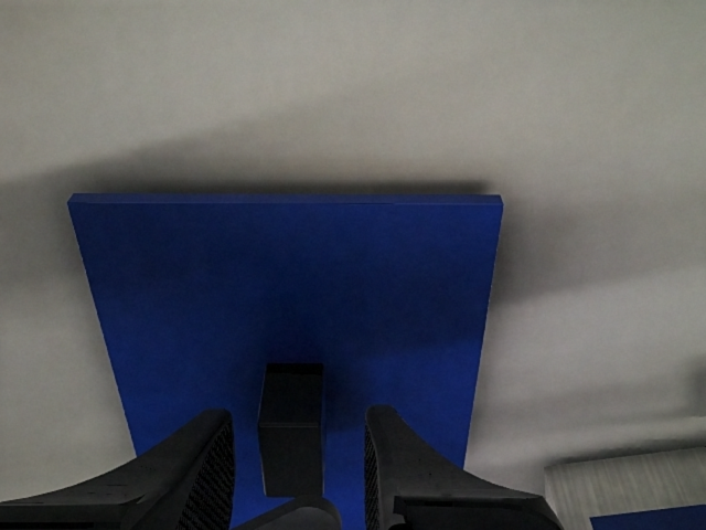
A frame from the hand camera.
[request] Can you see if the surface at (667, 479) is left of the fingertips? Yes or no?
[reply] No
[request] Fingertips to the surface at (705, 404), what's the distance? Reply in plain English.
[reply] Distance from the claw tips to the surface at (705, 404) is estimated at 111 mm.
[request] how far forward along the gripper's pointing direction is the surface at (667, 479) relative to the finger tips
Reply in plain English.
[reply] The along-axis distance from the fingertips to the surface at (667, 479) works out to 24 mm.
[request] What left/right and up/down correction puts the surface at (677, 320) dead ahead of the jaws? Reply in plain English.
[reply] Aiming the tool tip at the surface at (677, 320) without moving forward requires 92 mm to the right and 28 mm up.
